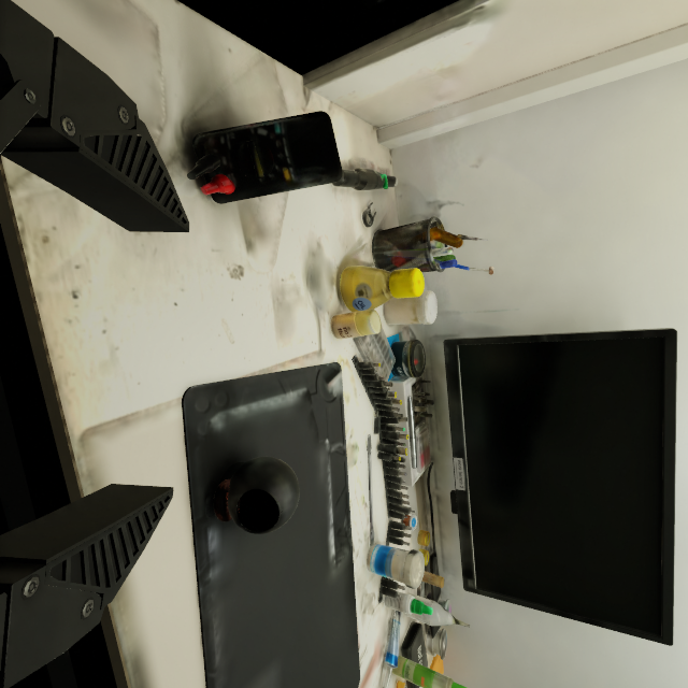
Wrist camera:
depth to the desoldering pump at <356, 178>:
0.59 m
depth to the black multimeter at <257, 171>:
0.39 m
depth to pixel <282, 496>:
0.37 m
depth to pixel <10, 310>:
0.63 m
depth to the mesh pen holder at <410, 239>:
0.64 m
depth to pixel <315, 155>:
0.39 m
